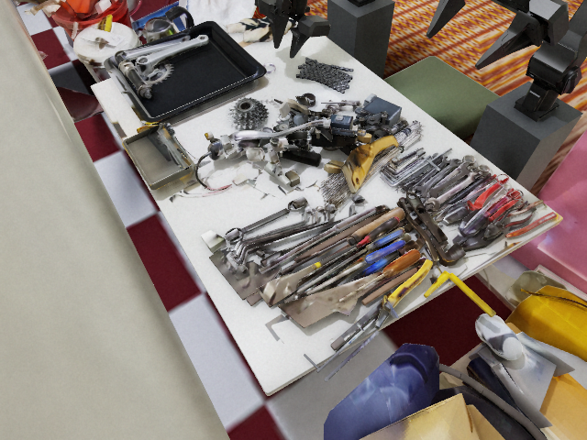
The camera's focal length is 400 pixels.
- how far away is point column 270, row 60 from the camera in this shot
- about 40.3 in
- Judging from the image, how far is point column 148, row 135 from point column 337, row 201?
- about 16.5 in
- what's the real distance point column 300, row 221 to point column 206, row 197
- about 7.6 in
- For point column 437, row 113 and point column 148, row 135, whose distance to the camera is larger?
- point column 437, row 113
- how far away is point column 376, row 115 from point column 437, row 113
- about 19.2 in
